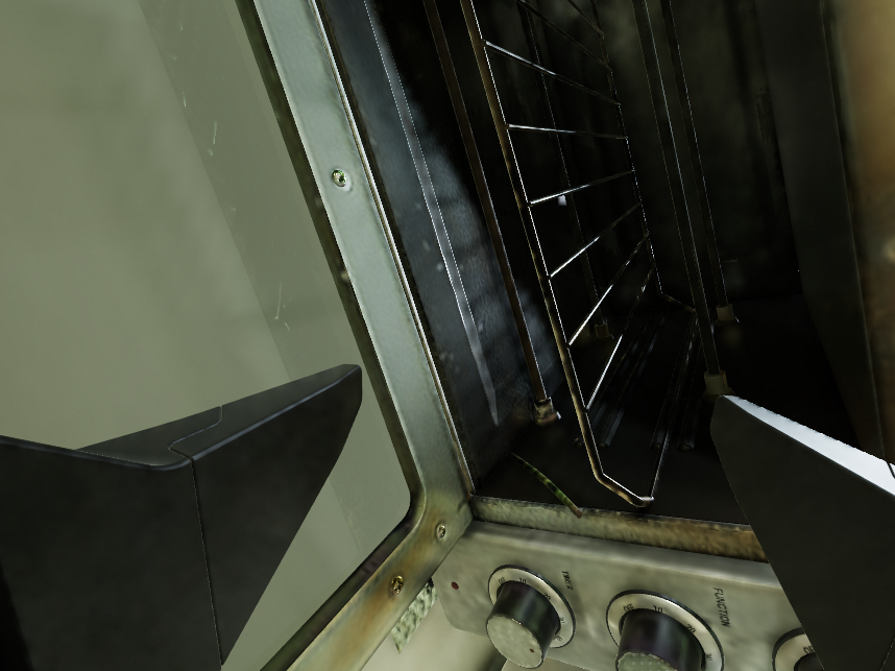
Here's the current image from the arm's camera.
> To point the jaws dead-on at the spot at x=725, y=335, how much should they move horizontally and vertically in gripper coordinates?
Right 150mm; down 65mm
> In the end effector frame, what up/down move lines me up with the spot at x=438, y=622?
Down 228mm
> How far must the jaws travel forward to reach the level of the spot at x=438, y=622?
117mm
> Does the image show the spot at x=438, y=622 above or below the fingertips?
Below
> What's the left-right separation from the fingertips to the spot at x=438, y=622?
Left 54mm
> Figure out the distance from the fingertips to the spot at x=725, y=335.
271mm
